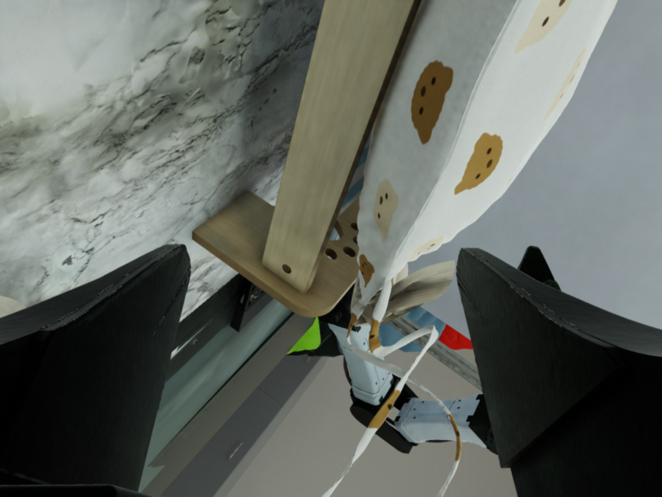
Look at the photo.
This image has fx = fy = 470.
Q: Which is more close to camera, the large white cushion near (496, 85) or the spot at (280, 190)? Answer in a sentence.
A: Of the large white cushion near (496, 85) and the spot at (280, 190), the camera is closer to the large white cushion near (496, 85).
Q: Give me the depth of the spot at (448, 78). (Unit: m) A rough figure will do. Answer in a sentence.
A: Along the camera's viewing axis, the spot at (448, 78) is 0.22 m out.
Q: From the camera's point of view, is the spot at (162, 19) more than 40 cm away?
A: no
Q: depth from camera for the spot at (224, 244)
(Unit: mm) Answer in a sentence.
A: From where the picture was taken, the spot at (224, 244) is about 445 mm away.
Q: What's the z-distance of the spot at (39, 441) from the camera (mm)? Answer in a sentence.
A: Looking through the camera, the spot at (39, 441) is about 80 mm away.
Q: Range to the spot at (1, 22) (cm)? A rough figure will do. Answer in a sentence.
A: The spot at (1, 22) appears at a camera distance of 20 cm.
